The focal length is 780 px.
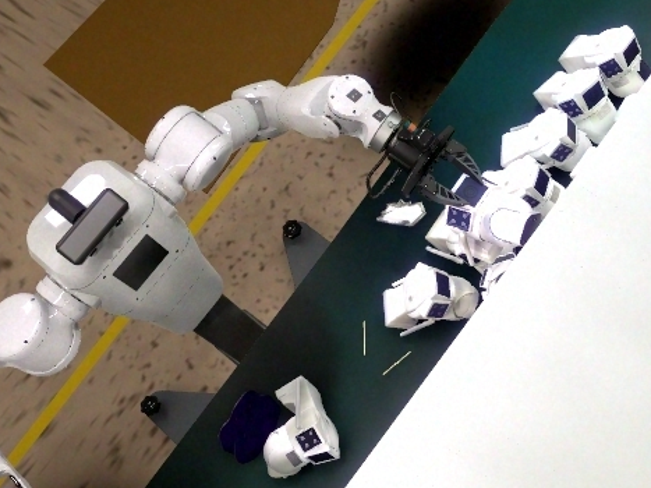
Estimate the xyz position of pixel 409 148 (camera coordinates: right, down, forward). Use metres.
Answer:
(0.141, -0.161, 1.315)

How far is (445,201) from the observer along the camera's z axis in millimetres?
1327

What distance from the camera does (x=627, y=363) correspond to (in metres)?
0.983

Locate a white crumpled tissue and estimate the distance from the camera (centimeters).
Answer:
[403,218], 175.9 centimeters

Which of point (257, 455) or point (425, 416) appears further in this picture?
point (257, 455)

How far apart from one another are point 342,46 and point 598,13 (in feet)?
4.217

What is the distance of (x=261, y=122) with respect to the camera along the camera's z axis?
1570mm

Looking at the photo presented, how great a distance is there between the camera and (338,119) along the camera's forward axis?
1.326 meters

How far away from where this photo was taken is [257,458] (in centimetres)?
165.4

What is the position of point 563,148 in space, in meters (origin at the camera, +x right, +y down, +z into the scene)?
(0.488, -0.196, 1.598)

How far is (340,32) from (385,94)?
353 mm

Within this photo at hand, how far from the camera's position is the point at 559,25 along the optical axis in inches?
73.12

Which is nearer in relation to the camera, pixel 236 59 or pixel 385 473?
pixel 385 473

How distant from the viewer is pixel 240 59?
3079 millimetres

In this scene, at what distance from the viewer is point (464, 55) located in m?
2.798

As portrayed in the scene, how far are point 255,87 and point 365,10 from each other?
5.196 ft

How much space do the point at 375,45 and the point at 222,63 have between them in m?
0.622

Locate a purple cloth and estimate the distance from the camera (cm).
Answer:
[244,417], 167.0 cm

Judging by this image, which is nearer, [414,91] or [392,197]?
[392,197]
